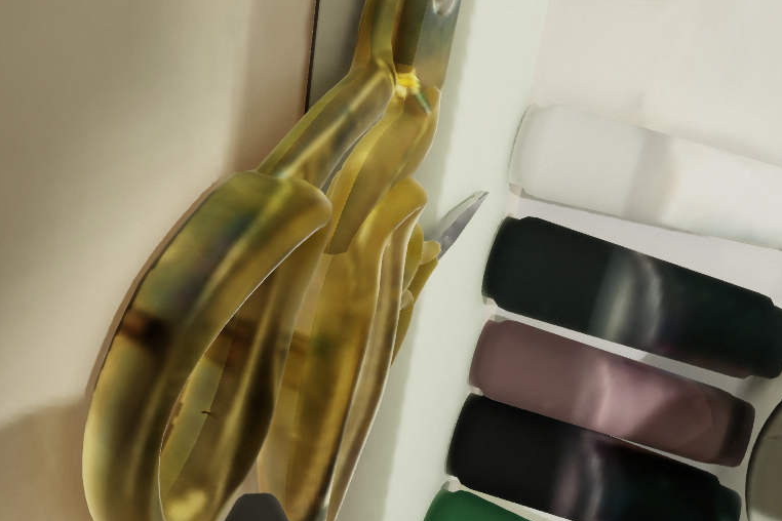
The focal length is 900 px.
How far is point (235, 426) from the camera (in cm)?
14.6
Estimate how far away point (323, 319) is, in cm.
17.1
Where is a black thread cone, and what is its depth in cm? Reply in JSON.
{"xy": [587, 467], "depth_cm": 39.1}
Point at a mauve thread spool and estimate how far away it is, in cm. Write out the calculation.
Position in the image: (593, 401)
Opposite edges: (600, 432), (624, 357)
Size in the image = √((624 − 600)² + (432 − 357)²) = 79 px
Real size ≈ 3.5 cm
Distance = focal length × real size / size in the image = 900 × 3.5 / 79 = 39.9 cm
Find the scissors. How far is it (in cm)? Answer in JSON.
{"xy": [321, 302], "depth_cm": 17.1}
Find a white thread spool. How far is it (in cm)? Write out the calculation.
Position in the image: (753, 192)
Opposite edges: (660, 224), (681, 138)
Size in the image = √((681 − 660)² + (224 − 138)²) = 89 px
Real size ≈ 3.4 cm
Distance = focal length × real size / size in the image = 900 × 3.4 / 89 = 34.4 cm
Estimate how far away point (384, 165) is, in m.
0.18
